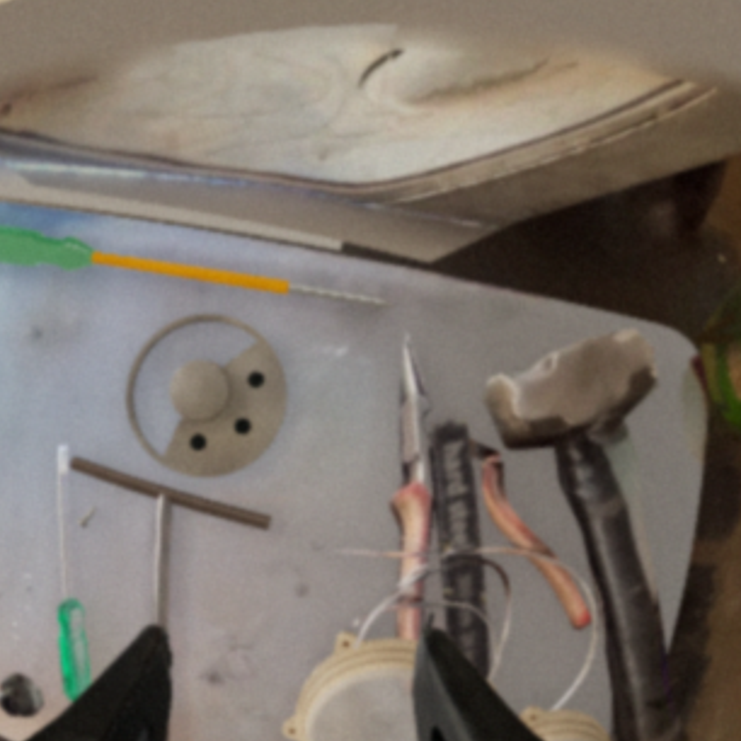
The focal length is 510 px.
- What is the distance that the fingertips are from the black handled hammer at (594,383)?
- about 213 mm
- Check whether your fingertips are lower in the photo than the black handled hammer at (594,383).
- yep
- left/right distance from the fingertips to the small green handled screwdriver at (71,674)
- left by 127 mm
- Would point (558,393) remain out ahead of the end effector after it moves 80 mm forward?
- yep
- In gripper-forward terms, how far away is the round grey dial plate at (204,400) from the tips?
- about 170 mm
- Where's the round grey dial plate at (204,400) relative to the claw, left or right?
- left
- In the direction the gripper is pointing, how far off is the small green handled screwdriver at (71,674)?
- about 78 mm
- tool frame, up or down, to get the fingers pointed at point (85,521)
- down
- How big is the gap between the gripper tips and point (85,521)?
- about 204 mm
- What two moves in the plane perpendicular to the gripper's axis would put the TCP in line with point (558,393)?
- right by 122 mm, then down by 16 mm
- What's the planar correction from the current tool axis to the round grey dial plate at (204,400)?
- left by 53 mm, then down by 28 mm
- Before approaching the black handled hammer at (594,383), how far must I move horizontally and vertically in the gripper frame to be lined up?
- right by 148 mm, then down by 16 mm
